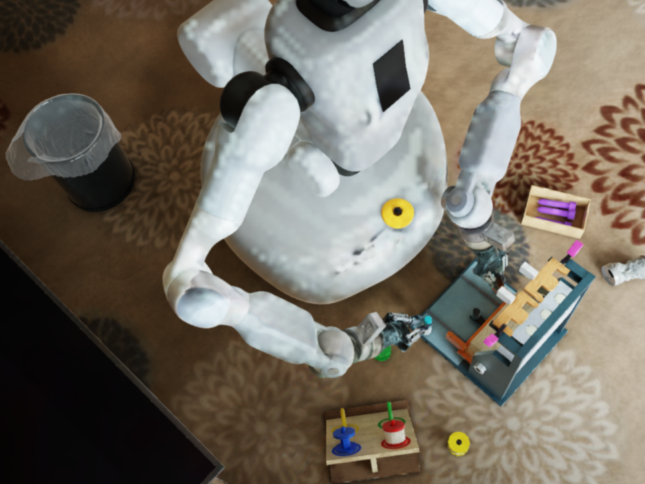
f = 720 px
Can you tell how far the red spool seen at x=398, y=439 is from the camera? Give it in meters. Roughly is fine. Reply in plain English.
The camera depth at the red spool seen at x=398, y=439 is 1.5m.
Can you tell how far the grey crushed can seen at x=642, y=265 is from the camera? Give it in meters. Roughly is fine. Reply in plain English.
The camera depth at the grey crushed can seen at x=642, y=265 is 1.7m.
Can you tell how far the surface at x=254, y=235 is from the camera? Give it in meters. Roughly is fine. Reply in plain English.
The camera depth at the surface at x=254, y=235 is 1.6m.
